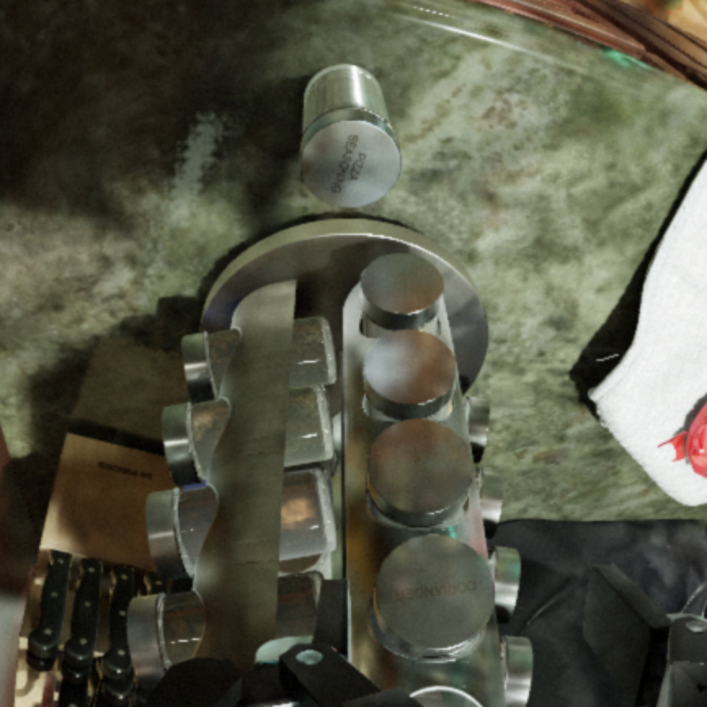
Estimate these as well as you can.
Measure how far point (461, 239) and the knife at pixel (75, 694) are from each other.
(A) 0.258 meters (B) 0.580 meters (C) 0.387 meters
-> C
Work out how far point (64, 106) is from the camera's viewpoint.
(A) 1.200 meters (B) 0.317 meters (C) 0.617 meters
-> B
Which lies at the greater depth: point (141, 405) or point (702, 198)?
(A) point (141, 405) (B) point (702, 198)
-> A
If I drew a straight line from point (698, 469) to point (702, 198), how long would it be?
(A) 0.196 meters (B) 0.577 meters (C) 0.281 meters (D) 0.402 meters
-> C
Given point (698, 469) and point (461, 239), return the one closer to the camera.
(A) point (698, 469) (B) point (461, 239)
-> B
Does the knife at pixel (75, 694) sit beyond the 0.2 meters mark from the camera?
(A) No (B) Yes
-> B
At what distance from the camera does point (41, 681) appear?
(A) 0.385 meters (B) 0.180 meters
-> A
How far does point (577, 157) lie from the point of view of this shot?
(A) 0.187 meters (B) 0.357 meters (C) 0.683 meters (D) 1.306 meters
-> B
